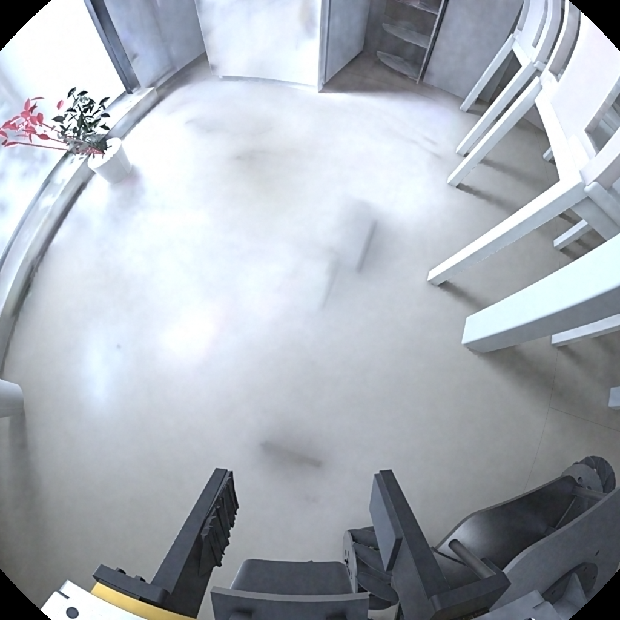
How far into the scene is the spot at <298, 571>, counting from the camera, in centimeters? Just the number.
3.9

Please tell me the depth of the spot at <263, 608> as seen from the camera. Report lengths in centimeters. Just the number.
2.7

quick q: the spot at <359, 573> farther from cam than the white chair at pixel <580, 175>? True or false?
True.

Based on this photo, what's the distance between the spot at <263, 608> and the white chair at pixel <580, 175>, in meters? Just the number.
0.447

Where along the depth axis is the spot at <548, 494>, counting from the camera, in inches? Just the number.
13.0

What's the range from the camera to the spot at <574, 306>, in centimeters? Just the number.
25.6

